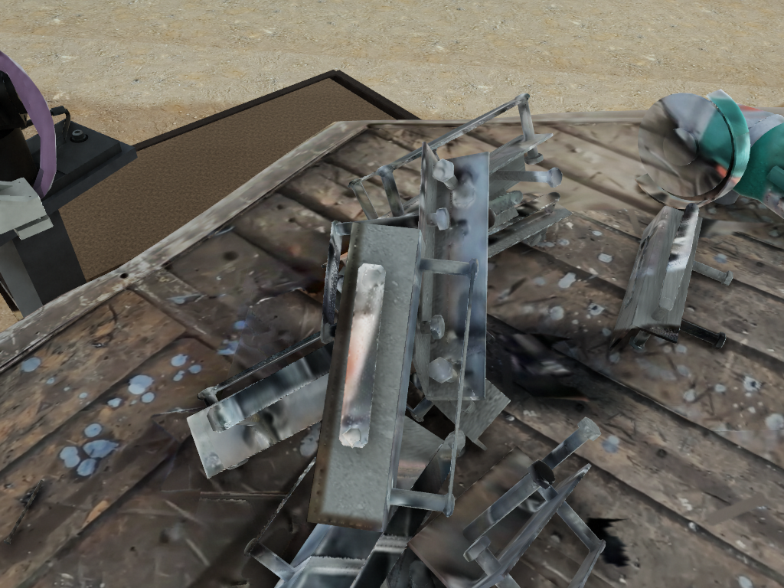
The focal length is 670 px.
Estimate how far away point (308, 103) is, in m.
1.326
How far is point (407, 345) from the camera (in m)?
0.371
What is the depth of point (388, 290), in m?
0.372
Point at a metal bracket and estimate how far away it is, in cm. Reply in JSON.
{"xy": [249, 425], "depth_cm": 41.4}
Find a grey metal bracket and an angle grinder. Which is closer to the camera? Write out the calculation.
Grey metal bracket: at (357, 488), depth ≈ 34.5 cm
Angle grinder: at (675, 151), depth ≈ 64.4 cm
Comparison: 34.5 < 64.4
Closer: grey metal bracket
